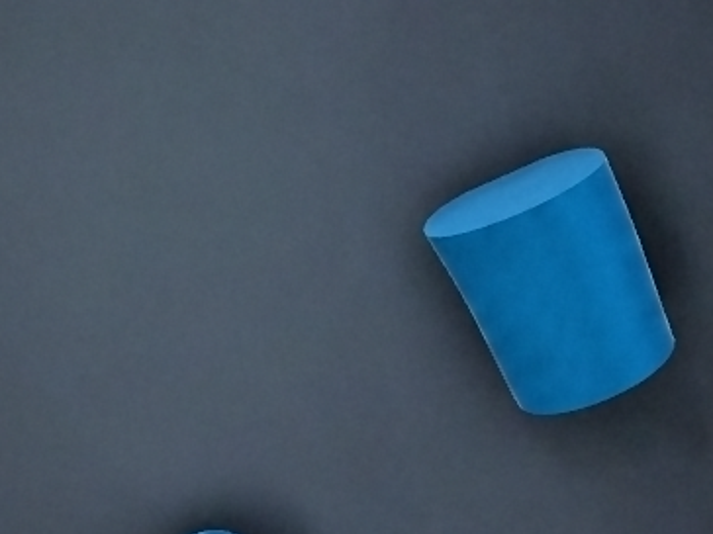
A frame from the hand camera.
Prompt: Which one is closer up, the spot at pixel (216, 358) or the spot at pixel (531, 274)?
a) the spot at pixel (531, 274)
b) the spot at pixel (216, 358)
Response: a

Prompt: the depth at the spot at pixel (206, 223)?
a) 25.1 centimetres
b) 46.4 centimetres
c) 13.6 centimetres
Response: c

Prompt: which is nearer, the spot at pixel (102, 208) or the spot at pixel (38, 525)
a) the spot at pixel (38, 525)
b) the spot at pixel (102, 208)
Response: b

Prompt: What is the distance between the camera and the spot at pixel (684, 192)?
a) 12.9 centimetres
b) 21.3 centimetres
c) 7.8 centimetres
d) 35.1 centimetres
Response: a

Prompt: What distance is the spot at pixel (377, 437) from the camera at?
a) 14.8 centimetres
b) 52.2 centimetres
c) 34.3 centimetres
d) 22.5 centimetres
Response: a

